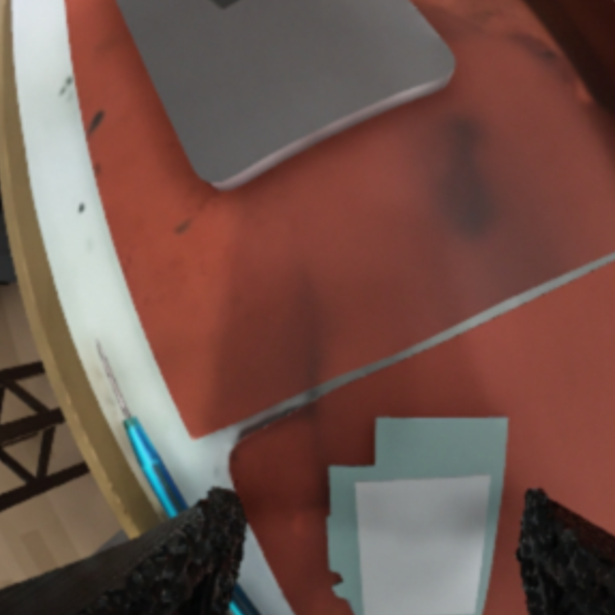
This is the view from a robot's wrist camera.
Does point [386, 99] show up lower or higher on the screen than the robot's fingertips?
Higher

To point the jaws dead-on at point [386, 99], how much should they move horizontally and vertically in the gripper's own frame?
Right by 0.1 cm, up by 9.8 cm

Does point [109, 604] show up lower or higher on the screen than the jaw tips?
Lower

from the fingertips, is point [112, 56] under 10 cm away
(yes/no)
No

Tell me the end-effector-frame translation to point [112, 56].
Left by 9.0 cm, up by 13.0 cm, forward by 4.9 cm

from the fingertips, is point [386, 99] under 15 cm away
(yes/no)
Yes

